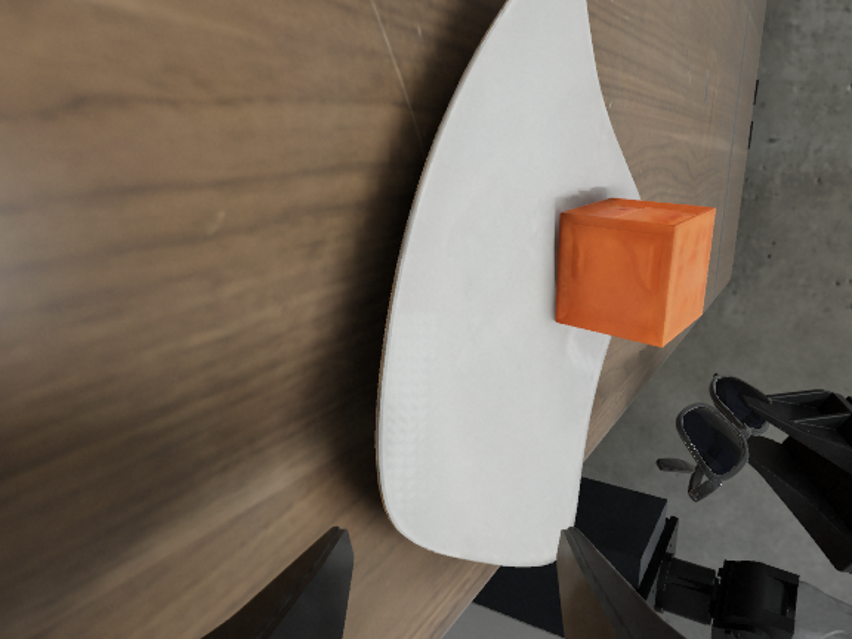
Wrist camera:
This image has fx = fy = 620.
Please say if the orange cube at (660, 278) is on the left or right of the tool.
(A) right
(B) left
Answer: A
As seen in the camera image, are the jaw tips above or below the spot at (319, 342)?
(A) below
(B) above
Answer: A
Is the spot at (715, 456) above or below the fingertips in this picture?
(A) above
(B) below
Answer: A
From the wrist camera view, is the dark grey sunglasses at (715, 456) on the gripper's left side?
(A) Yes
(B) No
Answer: B
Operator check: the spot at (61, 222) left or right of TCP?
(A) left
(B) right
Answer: A
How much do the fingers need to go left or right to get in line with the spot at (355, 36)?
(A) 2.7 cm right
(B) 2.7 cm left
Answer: B
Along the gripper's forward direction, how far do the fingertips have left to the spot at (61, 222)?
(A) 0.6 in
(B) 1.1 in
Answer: B
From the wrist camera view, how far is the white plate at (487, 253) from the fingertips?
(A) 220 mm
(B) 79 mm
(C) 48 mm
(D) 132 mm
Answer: D
